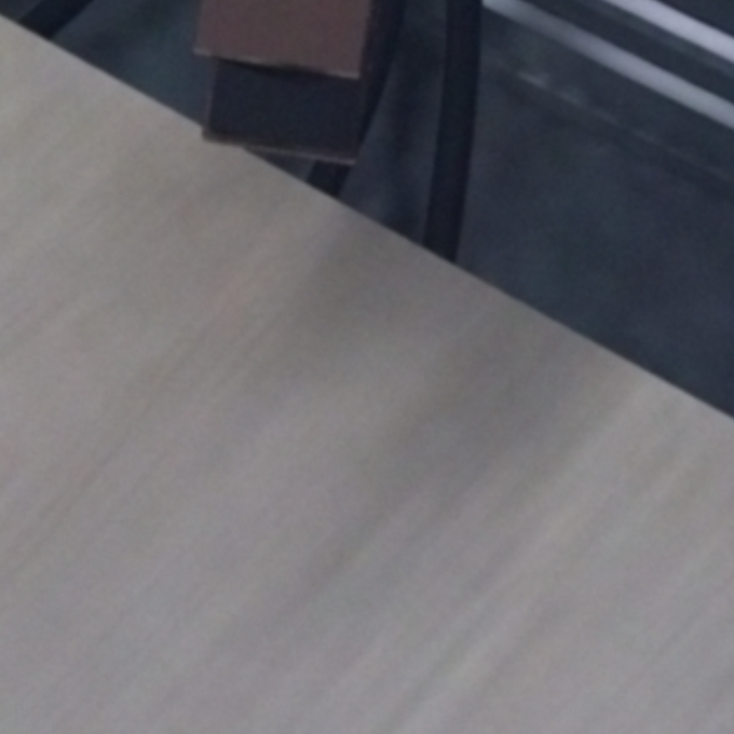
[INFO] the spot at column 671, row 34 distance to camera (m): 1.90
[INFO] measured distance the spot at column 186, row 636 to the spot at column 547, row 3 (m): 0.90
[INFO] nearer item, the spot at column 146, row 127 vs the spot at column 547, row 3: spot at column 146, row 127
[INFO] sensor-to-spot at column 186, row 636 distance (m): 1.04
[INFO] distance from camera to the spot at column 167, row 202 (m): 1.11
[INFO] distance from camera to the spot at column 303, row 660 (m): 1.04
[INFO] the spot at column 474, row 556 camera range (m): 1.05
